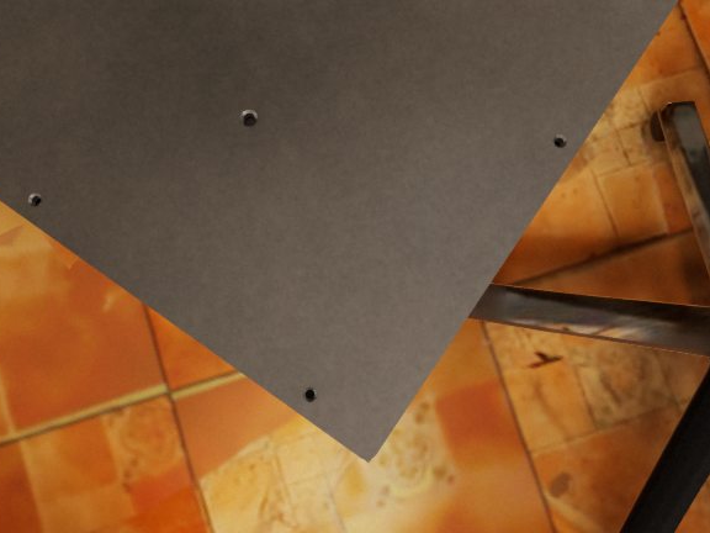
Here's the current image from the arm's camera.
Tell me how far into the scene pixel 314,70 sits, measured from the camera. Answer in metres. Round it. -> 0.55
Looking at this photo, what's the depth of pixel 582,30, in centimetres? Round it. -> 57
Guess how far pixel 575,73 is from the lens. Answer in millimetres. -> 560
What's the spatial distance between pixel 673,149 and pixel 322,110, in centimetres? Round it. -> 55
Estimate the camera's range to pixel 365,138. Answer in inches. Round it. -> 21
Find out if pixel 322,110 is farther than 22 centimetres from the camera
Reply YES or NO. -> YES
